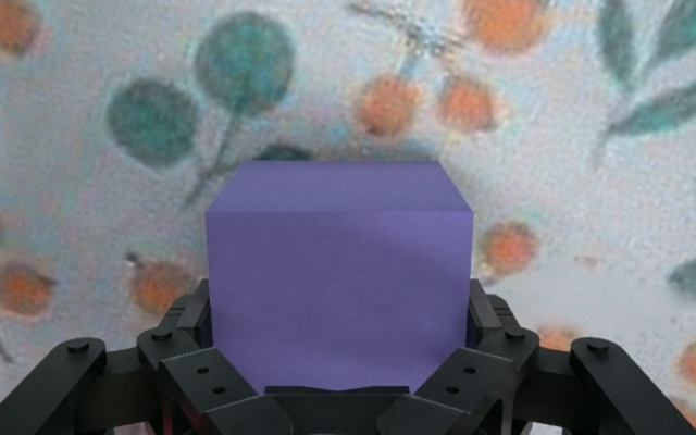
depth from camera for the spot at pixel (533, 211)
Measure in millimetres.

249

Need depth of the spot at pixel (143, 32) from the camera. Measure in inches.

9.1

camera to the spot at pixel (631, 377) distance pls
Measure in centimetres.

14.5

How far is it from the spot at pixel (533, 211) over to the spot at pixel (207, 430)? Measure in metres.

0.165

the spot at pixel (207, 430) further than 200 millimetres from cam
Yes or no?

no

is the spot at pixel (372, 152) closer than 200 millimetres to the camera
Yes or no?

no

